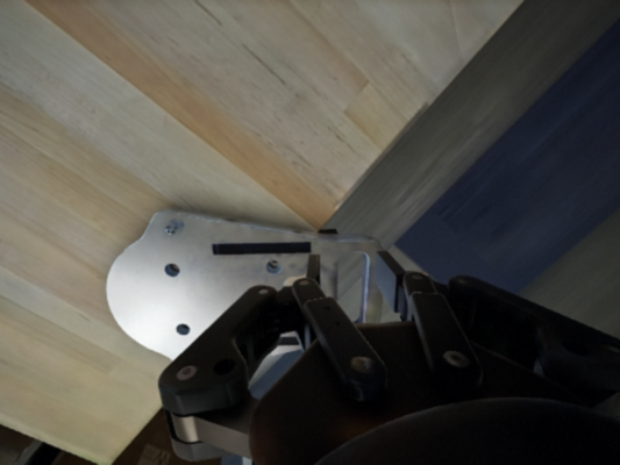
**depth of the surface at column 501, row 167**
1.027 m

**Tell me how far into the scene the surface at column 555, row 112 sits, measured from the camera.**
0.977 m

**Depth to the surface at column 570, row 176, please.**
1.056 m

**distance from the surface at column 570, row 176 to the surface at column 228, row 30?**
1.363 m

